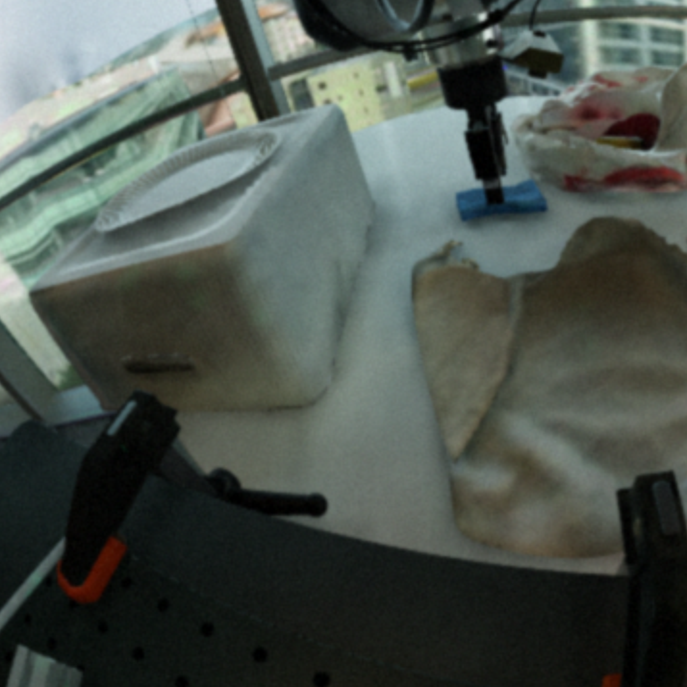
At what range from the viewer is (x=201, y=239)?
0.318 metres

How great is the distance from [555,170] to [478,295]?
0.273m

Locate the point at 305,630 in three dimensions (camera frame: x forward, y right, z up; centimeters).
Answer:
(15.2, -1.7, -11.0)

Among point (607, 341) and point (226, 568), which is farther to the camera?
point (607, 341)

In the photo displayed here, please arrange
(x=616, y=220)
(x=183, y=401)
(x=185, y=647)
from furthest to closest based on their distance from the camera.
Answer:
(x=183, y=401) > (x=616, y=220) > (x=185, y=647)

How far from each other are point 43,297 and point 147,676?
35.9cm

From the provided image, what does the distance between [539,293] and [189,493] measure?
296mm

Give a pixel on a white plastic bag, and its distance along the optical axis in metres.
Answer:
(568,127), 0.679 metres

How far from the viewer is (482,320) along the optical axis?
36.5 centimetres

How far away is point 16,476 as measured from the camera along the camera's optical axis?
10.37 inches

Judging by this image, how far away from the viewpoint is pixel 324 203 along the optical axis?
0.445 metres

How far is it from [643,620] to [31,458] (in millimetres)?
359

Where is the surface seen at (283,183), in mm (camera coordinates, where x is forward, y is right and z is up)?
(369, -52, 135)

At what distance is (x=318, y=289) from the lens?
409 millimetres

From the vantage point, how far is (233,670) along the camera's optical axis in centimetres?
13.6

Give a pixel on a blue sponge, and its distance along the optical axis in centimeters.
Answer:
(526, 193), 51.5 centimeters

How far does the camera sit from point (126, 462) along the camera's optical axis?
0.658 feet

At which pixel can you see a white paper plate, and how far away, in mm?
(239, 156), 473 mm

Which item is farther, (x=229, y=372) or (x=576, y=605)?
(x=229, y=372)

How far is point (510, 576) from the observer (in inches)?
5.72

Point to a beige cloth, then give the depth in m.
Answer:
(534, 356), 0.325 m
